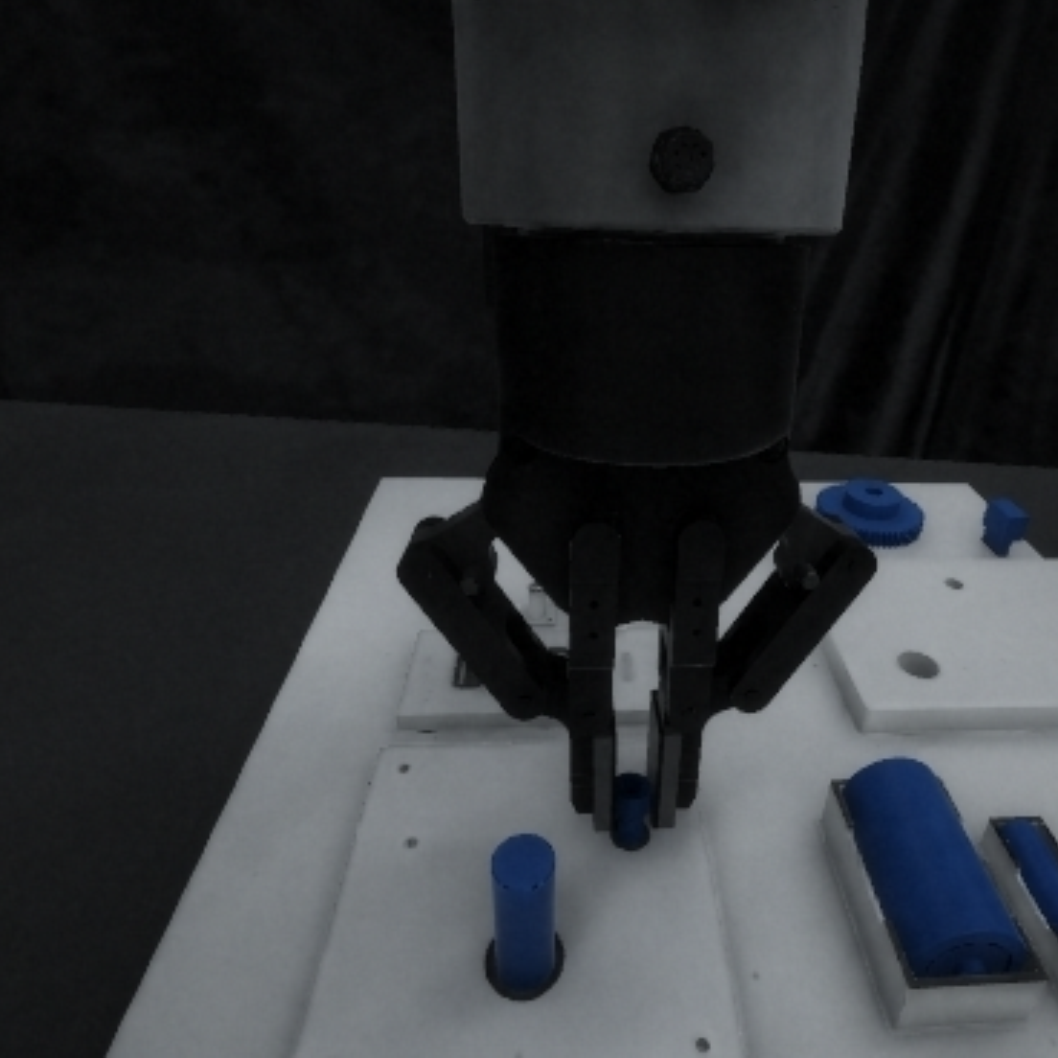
How wide is the large blue cylinder at (938,852) where the fingers would close on it? No need to be exact. Reply in plain English. -> A gripper closing on the large blue cylinder at (938,852) needs an opening of about 0.03m.
If I'm looking through this camera, how far away is the small blue fastener at (636,803)? No need to be exact. Reply in plain English. -> The small blue fastener at (636,803) has a depth from the camera of 0.23m.
Check which of the thin blue rod at (1036,858) and the blue short cylinder at (536,875) is farther from the camera. Reply in plain English. -> Of the thin blue rod at (1036,858) and the blue short cylinder at (536,875), the more distant from the viewpoint is the thin blue rod.
